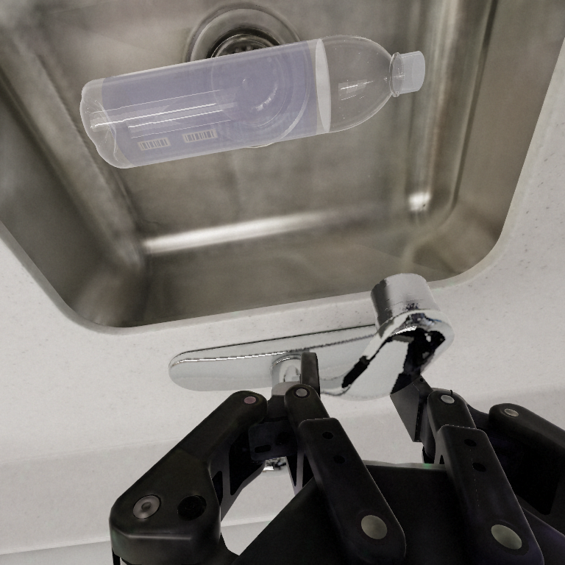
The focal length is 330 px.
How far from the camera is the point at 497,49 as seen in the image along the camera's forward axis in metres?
0.258

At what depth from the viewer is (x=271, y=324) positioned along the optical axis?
0.314 metres

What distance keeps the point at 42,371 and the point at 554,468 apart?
402 millimetres

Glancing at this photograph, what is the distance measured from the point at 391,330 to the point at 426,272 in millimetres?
247

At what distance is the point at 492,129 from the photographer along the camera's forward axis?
0.912ft

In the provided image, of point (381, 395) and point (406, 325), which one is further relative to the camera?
point (381, 395)

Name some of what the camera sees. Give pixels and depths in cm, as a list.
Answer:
- chrome sink tap [419, 317]: 10.5 cm
- clear water bottle [201, 102]: 26.1 cm

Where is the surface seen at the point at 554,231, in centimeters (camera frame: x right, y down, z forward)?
(21.8, -4.1, 26.7)

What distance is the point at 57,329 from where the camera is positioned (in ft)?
0.985

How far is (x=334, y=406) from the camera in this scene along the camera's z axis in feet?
1.367

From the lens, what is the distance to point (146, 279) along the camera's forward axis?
0.393 metres

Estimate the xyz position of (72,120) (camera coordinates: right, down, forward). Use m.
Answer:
(-0.203, -0.157, 0.321)

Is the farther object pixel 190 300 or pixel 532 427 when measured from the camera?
pixel 190 300

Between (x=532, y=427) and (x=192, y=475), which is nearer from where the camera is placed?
(x=192, y=475)

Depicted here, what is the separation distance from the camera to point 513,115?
0.251 meters

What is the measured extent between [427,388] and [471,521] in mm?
66

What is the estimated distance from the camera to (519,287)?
0.999 feet

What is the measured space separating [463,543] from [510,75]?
30.4cm
